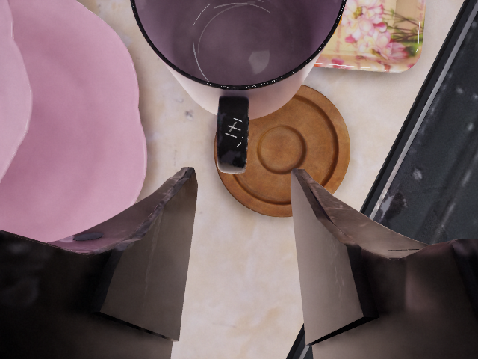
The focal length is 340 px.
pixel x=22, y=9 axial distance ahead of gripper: 0.180 metres
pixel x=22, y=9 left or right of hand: left
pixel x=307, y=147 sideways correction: right by 0.054 metres
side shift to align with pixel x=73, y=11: left by 0.136 metres
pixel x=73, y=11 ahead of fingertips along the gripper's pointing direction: 0.172 metres
